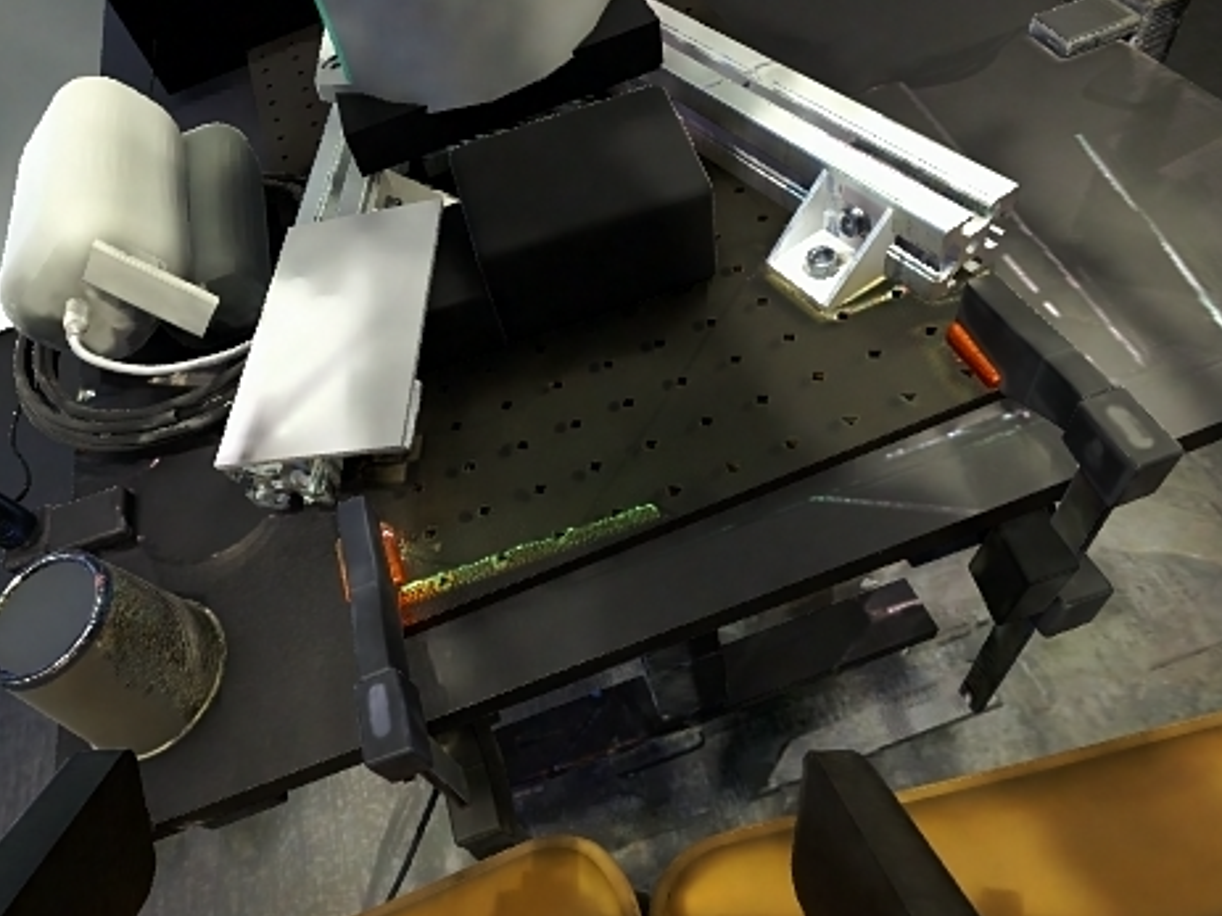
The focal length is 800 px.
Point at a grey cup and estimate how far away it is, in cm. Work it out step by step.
Location: (170, 653)
Endpoints: (68, 728), (135, 575)
Span in pixels = sqrt((135 - 68)^2 + (728 - 575)^2) = 167 px
True span ≈ 6.1 cm
Depth = focal length * true span / span in pixels = 800 * 6.1 / 167 = 29.2 cm
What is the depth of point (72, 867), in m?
0.086
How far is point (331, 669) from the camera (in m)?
0.332
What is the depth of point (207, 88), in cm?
64.5
